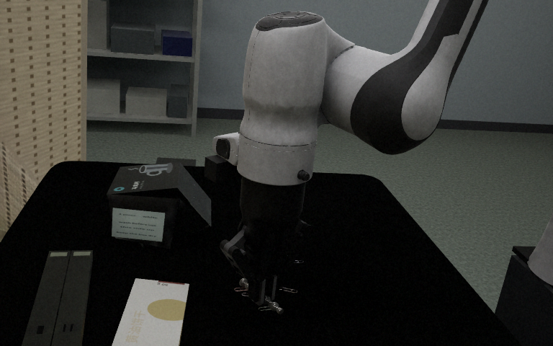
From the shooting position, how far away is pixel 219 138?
65.7cm

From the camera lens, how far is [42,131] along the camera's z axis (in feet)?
4.945

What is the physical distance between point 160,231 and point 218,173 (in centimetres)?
23.3

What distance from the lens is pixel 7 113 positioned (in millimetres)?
1374

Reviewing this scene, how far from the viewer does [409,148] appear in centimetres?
57.4

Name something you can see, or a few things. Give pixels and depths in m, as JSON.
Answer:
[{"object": "long dark grey box", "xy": [63, 319], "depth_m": 0.642}, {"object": "dark grey cardboard box", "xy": [150, 215], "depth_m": 0.826}]

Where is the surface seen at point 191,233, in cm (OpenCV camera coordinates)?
(-13.1, 9.4, 85.1)

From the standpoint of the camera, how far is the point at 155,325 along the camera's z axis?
2.128ft

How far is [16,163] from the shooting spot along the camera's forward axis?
1441 mm

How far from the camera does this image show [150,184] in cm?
83.2

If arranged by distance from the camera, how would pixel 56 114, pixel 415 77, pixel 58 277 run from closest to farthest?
pixel 415 77, pixel 58 277, pixel 56 114

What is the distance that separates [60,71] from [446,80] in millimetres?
1246

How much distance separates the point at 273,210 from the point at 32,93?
1.073 m

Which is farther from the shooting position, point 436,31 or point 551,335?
point 551,335

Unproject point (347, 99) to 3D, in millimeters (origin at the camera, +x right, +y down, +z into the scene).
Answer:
(74, -77, 576)

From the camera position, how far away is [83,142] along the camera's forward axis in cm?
169.3

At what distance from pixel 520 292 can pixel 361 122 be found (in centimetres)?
55.9

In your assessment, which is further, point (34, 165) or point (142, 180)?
point (34, 165)
